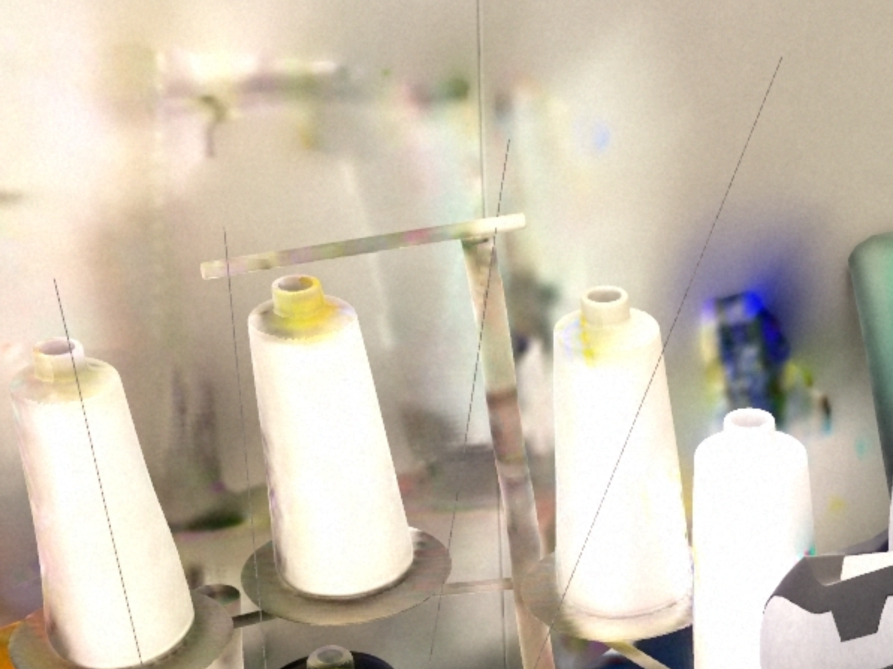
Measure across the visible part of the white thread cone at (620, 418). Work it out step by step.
Actual size ≈ 20.5 cm
Endpoints: (618, 287), (624, 613)
Size in pixels = √((624 − 618)² + (613 − 287)²) = 326 px
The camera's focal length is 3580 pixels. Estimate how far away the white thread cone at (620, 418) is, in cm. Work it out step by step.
Depth = focal length × actual size ÷ size in pixels = 3580 × 20.5 ÷ 326 = 225.1 cm
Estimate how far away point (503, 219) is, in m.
2.164
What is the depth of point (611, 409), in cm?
215.9
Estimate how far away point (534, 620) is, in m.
2.309
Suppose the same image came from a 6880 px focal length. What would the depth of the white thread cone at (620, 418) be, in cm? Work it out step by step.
Depth = focal length × actual size ÷ size in pixels = 6880 × 20.5 ÷ 326 = 432.6 cm
